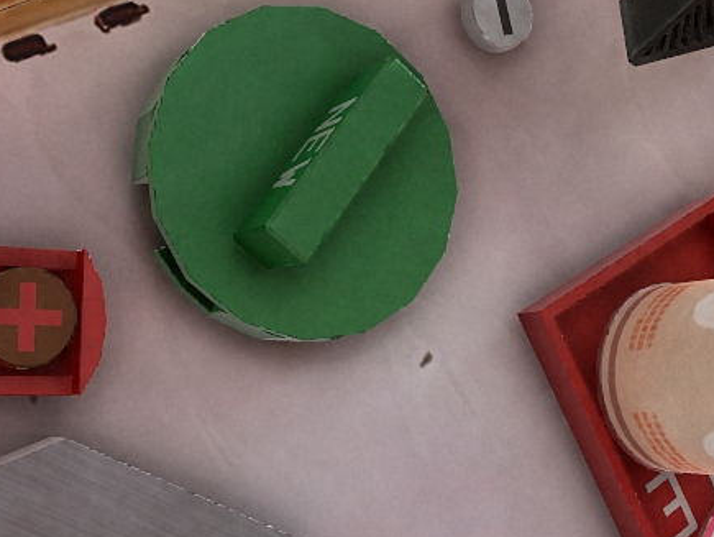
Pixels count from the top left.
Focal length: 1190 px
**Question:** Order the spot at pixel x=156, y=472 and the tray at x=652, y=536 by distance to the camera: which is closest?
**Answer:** The spot at pixel x=156, y=472

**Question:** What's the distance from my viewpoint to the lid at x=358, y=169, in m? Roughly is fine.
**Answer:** 0.30 metres

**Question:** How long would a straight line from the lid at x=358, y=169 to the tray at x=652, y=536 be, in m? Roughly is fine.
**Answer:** 0.15 metres

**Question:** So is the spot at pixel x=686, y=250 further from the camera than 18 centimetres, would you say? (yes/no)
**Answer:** Yes

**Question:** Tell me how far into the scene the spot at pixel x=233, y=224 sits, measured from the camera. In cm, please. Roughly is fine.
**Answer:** 31 centimetres

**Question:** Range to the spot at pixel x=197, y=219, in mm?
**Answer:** 303 millimetres

